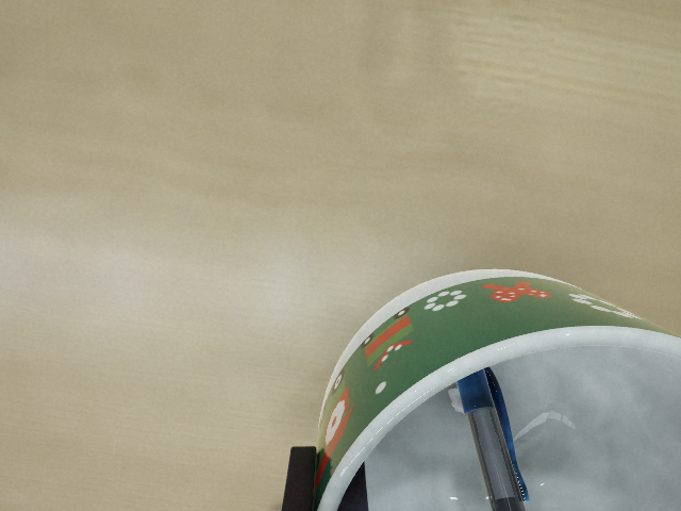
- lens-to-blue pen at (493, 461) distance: 14.7 cm
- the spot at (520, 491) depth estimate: 14.5 cm
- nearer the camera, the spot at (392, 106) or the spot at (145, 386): The spot at (392, 106)
